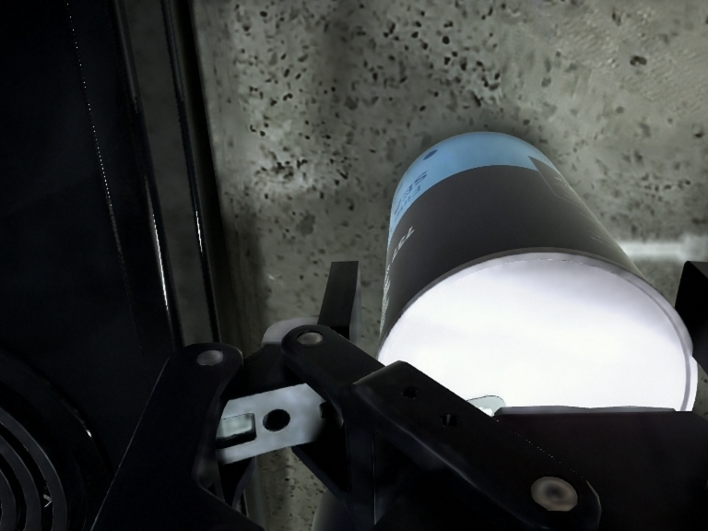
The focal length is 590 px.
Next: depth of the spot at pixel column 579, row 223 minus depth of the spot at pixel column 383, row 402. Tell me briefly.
Around 2.9 in, I think.
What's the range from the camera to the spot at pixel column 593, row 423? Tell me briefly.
About 3.7 in.
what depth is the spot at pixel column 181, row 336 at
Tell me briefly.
It's 10.0 in away.
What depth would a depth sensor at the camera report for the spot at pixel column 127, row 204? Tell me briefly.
Depth: 9.0 in.
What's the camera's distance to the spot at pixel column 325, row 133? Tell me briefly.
Depth: 10.6 in.
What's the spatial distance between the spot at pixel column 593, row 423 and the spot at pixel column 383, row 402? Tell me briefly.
Around 1.4 in.
